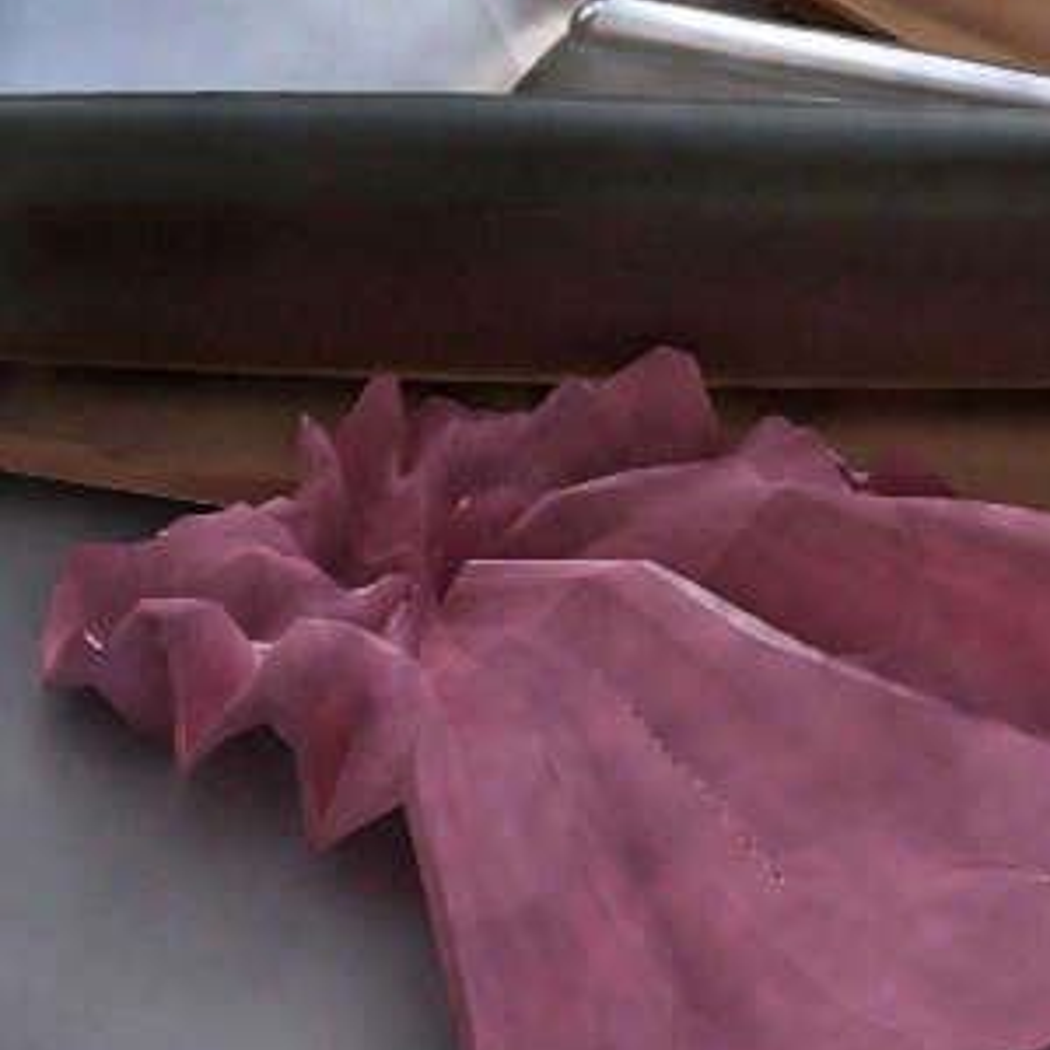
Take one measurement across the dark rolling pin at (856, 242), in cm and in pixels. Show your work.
Physical span ≈ 3.0 cm
Edges: (853, 384), (859, 102)
Span in pixels = √((859 - 853)² + (384 - 102)²) = 282 px
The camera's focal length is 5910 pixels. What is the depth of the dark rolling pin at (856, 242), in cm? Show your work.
Depth = focal length · physical span / span in pixels = 5910 · 3.0 / 282 = 62.9 cm
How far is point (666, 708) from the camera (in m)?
0.58
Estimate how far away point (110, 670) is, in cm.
58.2
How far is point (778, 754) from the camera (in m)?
0.58
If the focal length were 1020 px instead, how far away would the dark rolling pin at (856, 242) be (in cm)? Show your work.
Depth = focal length · physical span / span in pixels = 1020 · 3.0 / 282 = 10.9 cm
